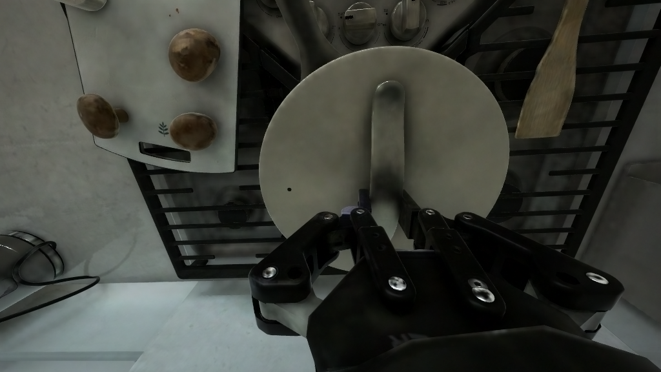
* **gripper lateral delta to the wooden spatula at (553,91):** 24.7 cm to the right
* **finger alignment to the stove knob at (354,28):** 1.8 cm to the left, 15.8 cm up
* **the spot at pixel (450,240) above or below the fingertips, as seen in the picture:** below
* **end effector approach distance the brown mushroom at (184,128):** 10.8 cm
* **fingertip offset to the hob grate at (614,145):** 36.2 cm to the right, 1.3 cm up, 16.7 cm forward
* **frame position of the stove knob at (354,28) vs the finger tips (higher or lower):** higher
